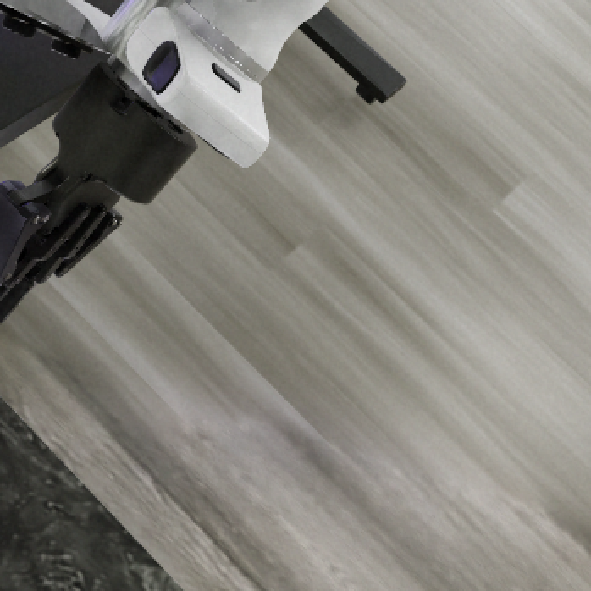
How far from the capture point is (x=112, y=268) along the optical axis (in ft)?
5.09

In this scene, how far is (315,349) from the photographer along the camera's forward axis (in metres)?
1.61

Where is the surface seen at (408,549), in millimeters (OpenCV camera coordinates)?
(173, 393, 1500)

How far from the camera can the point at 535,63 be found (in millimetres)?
2118

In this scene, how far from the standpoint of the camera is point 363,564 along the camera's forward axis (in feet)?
4.80

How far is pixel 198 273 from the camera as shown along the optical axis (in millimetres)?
1601

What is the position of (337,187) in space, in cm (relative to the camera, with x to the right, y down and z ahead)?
(7.4, -19.5, 178.4)

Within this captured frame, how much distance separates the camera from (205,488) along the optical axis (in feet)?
4.70

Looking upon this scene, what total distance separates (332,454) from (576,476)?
0.44 metres

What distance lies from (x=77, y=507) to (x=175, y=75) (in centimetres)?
22.0

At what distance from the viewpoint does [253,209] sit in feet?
5.57

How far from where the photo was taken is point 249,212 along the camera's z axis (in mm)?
1692

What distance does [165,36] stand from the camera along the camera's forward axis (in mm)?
504

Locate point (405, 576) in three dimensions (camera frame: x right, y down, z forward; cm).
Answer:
(16.6, 42.9, 147.7)
